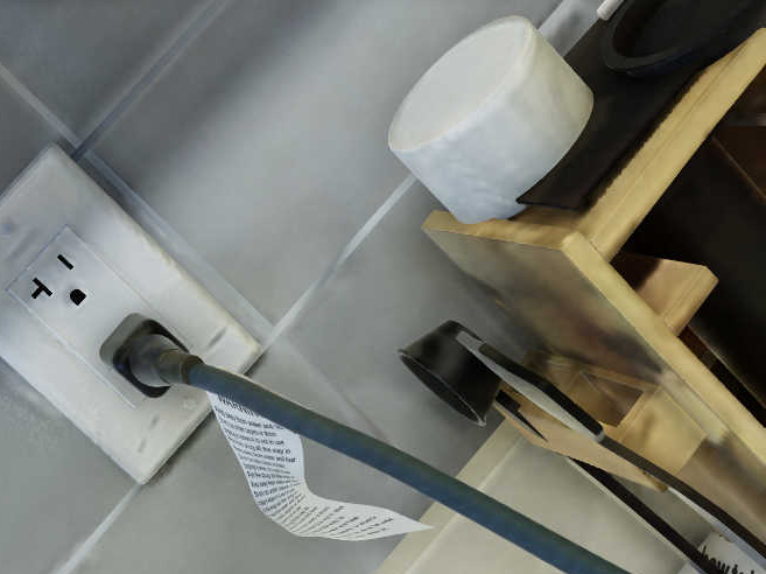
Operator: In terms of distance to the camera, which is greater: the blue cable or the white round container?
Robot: the white round container
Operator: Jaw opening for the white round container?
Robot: ~6.5 centimetres
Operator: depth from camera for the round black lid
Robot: ~56.9 centimetres
